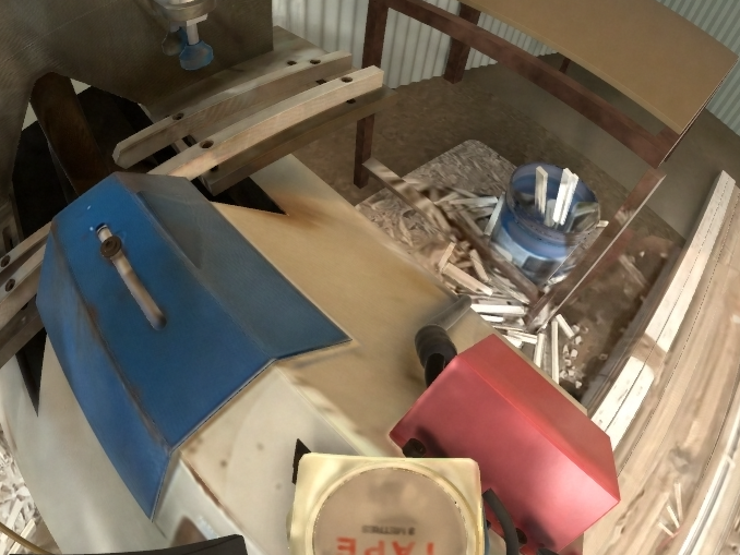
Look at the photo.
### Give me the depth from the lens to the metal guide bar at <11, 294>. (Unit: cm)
It's roughly 23.7 centimeters from the lens.

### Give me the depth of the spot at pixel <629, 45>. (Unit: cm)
It's roughly 96.4 centimeters from the lens.

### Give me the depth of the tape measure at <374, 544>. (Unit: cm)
It's roughly 10.8 centimeters from the lens.

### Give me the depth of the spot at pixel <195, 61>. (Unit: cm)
It's roughly 26.3 centimeters from the lens.

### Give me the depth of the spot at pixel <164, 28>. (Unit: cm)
It's roughly 33.0 centimeters from the lens.

